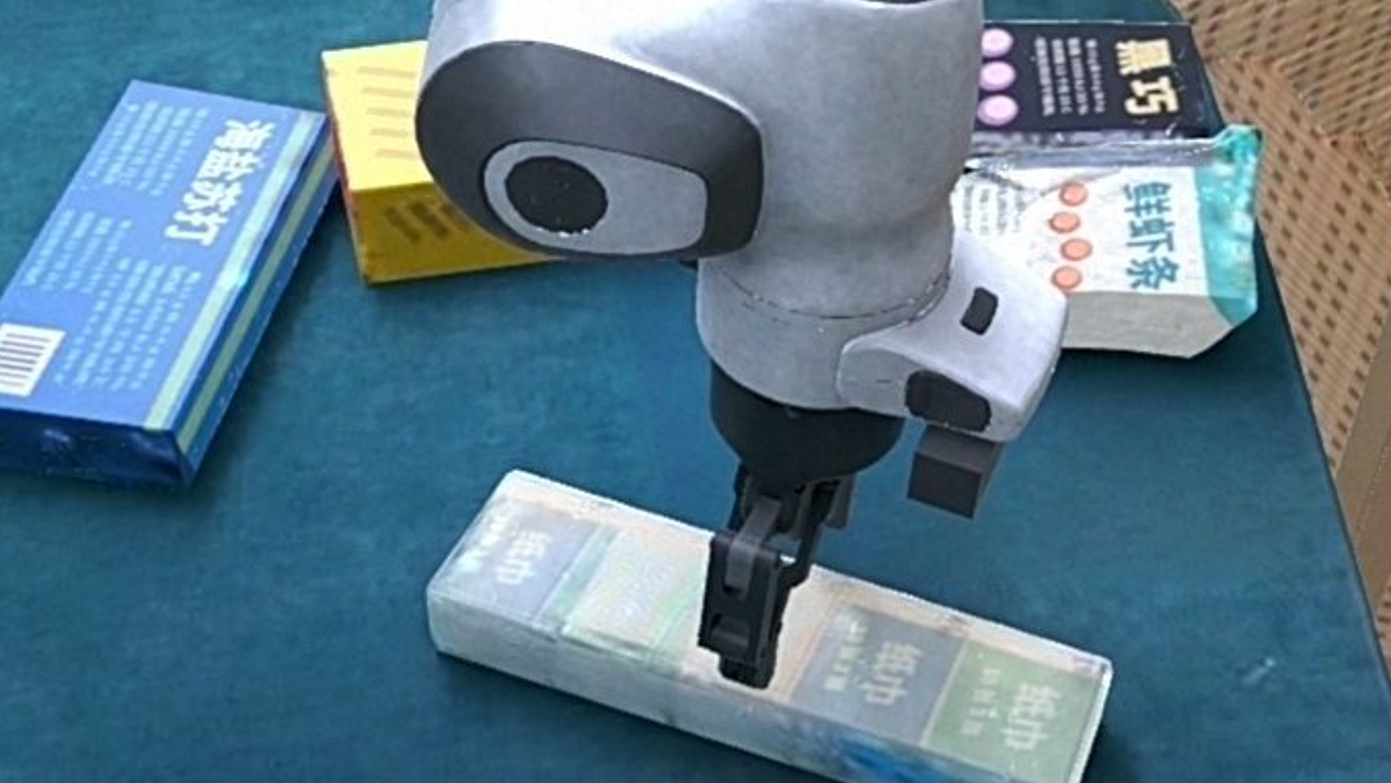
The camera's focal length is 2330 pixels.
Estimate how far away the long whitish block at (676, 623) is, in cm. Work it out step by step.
Actual span ≈ 28.3 cm
Edges: (452, 551), (1086, 756)
Span in the image = √((1086 − 452)² + (756 − 551)²) = 666 px
Distance from the camera = focal length × actual span / span in the image = 2330 × 28.3 / 666 = 99.0 cm
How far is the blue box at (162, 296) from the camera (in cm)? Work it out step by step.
Actual span ≈ 10.9 cm
Edges: (37, 235), (258, 343)
Span in the image = √((258 − 37)² + (343 − 235)²) = 246 px
Distance from the camera = focal length × actual span / span in the image = 2330 × 10.9 / 246 = 103.2 cm
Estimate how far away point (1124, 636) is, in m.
1.06
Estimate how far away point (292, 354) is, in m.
1.11
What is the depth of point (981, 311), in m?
0.82
